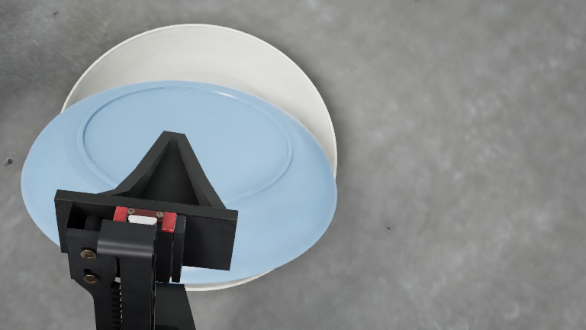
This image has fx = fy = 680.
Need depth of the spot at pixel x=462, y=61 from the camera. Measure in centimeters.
Judging by eye, the spot at pixel x=462, y=61 is 56.4 cm from the camera.
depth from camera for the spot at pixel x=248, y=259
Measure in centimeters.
Judging by eye, the spot at pixel x=248, y=259 is 36.6 cm from the camera.
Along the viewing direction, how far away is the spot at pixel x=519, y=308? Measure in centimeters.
The spot at pixel x=519, y=308 has a depth from the camera of 50.6 cm.
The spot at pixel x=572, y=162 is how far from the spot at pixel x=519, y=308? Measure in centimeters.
The distance from the spot at pixel x=519, y=308 to the spot at pixel x=572, y=162 is 13.0 cm.
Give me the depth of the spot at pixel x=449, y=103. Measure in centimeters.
In this image, the depth of the spot at pixel x=449, y=103 is roughly 55.0 cm.
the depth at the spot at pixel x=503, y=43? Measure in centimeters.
The camera's distance to the spot at pixel x=503, y=43 comes out to 57.4 cm.
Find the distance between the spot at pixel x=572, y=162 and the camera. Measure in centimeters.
The estimated depth of the spot at pixel x=572, y=162 from the camera is 54.9 cm.
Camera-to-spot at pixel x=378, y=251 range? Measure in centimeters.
From where the picture was taken, the spot at pixel x=378, y=251 is about 50.4 cm away.
